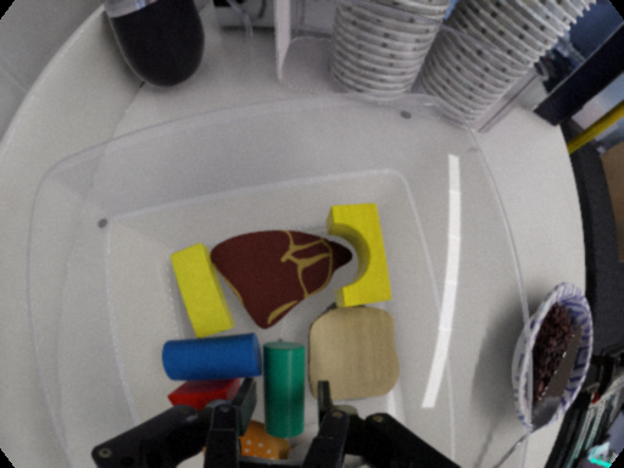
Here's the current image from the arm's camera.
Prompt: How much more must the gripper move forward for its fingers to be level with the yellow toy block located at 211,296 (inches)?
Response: For the fingertips to be even with the yellow toy block located at 211,296, the arm must advance 0.4 in.

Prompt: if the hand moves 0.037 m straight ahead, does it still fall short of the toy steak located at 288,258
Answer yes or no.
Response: No

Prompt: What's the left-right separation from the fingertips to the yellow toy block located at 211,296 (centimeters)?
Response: To line the gripper up with the yellow toy block located at 211,296, it needs to move 5.0 cm to the left.

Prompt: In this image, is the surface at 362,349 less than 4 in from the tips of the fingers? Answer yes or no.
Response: Yes

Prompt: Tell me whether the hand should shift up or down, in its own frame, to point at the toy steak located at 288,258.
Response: For pointing at the toy steak located at 288,258, the required vertical shift in the gripper frame is up.

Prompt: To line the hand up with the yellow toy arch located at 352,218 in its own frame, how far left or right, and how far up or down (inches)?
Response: The in-plane displacement from the gripper axis to the yellow toy arch located at 352,218 amounts to 1.6 in to the right and 4.4 in up.

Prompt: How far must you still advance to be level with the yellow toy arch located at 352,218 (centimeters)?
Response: Along the gripper's pointing direction, the yellow toy arch located at 352,218 lies ahead of the fingertips by 1.0 cm.

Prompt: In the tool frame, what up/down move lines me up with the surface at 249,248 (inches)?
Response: In the gripper's own frame, the vertical correction needed to align with the surface at 249,248 is 3.7 in up.

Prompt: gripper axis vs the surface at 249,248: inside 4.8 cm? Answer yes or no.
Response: No

